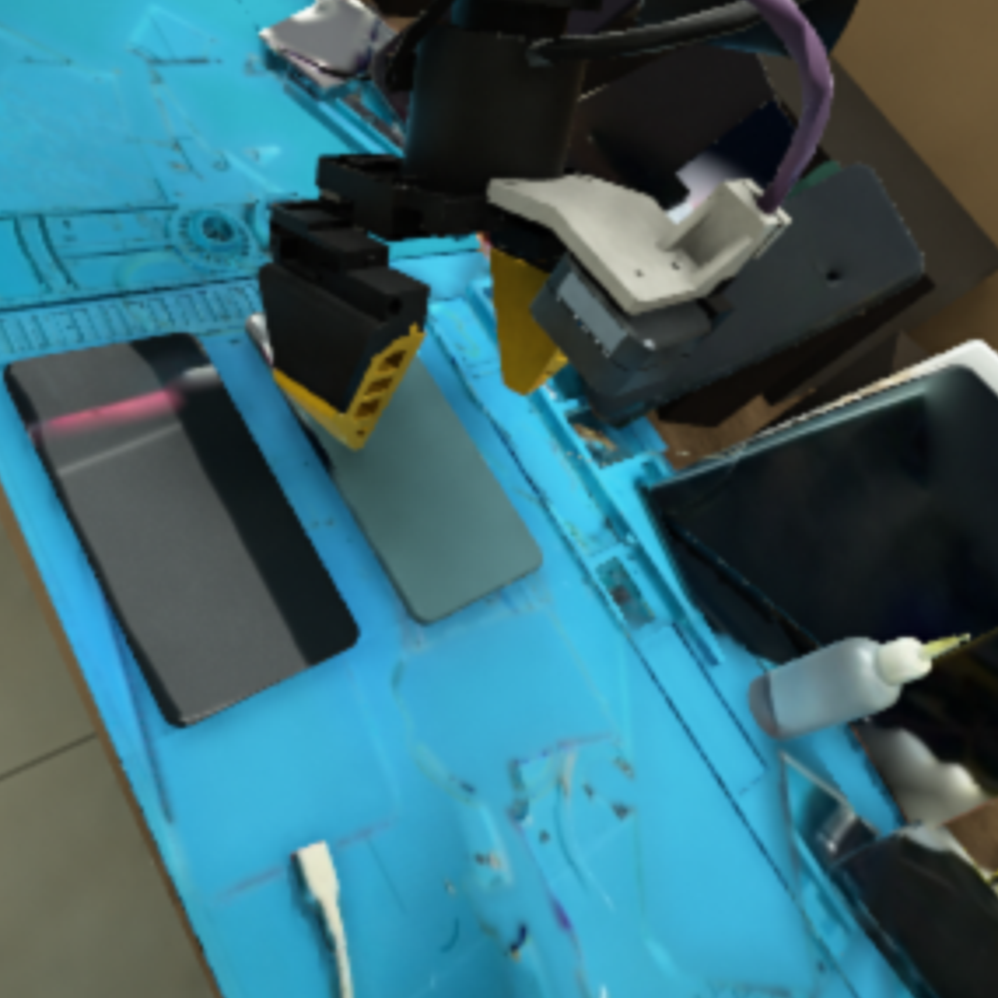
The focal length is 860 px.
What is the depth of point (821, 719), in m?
0.377
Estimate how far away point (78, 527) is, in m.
0.299
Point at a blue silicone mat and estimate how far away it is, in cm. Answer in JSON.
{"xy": [117, 674], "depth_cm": 28.4}
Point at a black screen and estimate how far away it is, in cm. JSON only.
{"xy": [201, 523], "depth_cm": 32.1}
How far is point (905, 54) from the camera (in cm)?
54.7
